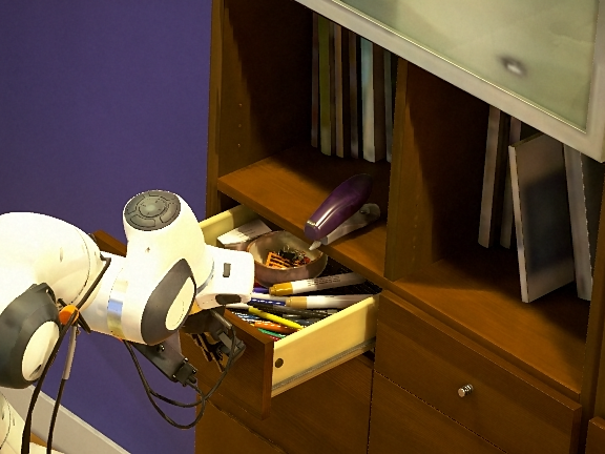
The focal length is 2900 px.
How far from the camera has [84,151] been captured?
4.938 meters

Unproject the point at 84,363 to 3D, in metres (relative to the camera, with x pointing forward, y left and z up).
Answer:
(5.159, 0.388, -0.242)

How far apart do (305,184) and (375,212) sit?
0.418 ft

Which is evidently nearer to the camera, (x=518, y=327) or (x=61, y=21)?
(x=518, y=327)

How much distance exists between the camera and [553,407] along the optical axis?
11.879 feet

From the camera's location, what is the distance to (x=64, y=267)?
3185 millimetres

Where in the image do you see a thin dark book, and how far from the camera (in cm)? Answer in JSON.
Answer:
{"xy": [354, 142], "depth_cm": 406.6}

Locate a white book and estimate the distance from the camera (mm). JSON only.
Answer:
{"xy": [368, 56], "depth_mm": 3998}

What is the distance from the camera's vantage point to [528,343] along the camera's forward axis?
3.693 meters

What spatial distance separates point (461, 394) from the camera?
3.722 metres

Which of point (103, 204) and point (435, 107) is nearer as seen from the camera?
point (435, 107)

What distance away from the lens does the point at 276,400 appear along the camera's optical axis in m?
4.058

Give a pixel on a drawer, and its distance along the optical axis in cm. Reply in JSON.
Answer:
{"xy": [431, 366], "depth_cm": 377.5}

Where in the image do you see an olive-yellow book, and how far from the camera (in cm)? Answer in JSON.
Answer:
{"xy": [331, 101], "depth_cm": 404.3}

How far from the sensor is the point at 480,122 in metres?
3.793

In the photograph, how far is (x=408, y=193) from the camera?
3.748 metres

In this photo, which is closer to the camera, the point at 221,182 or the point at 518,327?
the point at 518,327

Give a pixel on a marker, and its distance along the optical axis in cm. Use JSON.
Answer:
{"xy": [311, 287], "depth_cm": 395.8}

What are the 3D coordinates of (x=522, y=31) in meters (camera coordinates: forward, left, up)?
(3.441, -0.261, 0.232)

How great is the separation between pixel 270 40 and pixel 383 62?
16.4cm

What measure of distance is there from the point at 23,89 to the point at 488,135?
1.414m

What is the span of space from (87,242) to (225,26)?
0.720 meters
